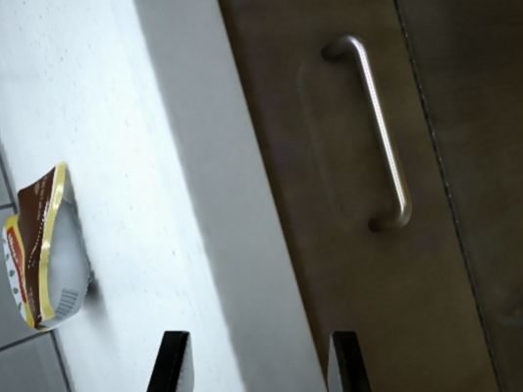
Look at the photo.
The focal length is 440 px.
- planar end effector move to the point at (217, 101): left by 0.017m, up by 0.055m
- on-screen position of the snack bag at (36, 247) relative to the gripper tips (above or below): above
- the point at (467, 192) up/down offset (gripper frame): down by 0.038m
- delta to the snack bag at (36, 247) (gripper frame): left by 0.161m, down by 0.074m, forward by 0.168m
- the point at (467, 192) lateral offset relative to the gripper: right by 0.144m
